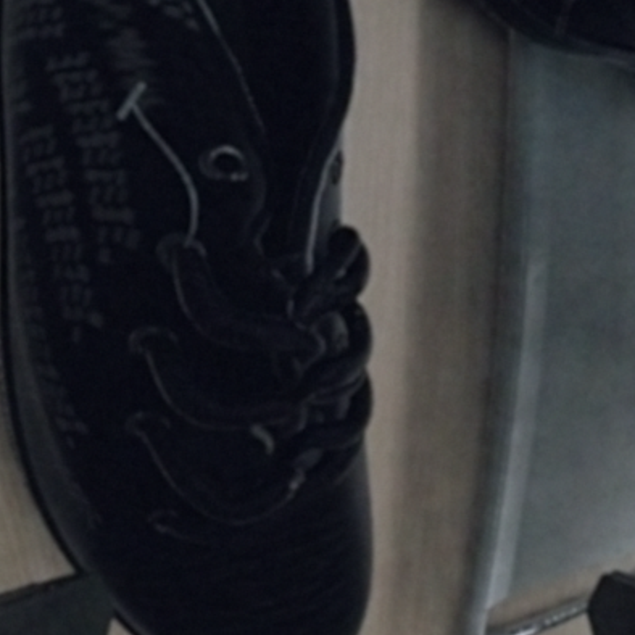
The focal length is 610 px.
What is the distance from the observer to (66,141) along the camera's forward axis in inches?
4.23

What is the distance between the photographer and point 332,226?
111 mm

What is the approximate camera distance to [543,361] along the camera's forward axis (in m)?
0.27

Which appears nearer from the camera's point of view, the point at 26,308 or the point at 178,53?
the point at 178,53

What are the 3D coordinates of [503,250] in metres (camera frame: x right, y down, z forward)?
(0.080, -0.030, 0.251)

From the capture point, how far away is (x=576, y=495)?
11.32 inches

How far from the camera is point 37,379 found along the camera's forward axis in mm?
122

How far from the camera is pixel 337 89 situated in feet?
0.31

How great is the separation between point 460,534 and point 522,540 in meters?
0.04

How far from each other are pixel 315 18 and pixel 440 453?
17.9 cm

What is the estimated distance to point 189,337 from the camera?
0.354 ft

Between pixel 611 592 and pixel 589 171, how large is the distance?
0.789ft

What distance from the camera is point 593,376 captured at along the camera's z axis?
28.7 cm

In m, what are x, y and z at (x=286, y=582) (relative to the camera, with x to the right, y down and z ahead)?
(-0.009, 0.068, 0.147)

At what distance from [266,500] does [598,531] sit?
0.26 m

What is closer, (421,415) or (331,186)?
(331,186)
